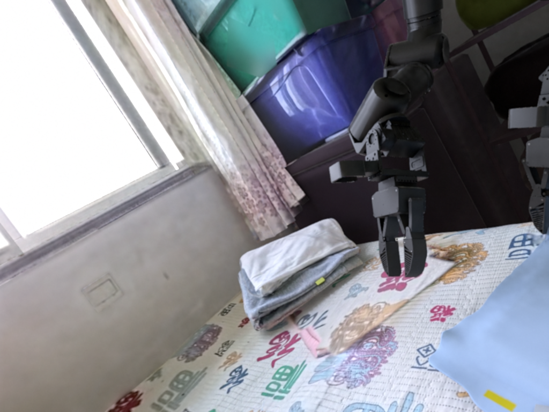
Operator: What is the depth value of the white folded garment at 272,272?
Robot: Approx. 990 mm
Operator: Of the grey folded garment at 279,298 and the purple storage box at 328,88, which lies nearer to the camera?
Robot: The grey folded garment
Operator: Need depth of the white wall switch at 103,295 from the camera.
Robot: Approx. 1040 mm
Operator: Is the camera more than 3000 mm away from the point at 142,97?
Robot: No
Operator: For the point at 58,5 and the point at 283,19, how much farther from the camera is the first?
Robot: Approx. 315 mm
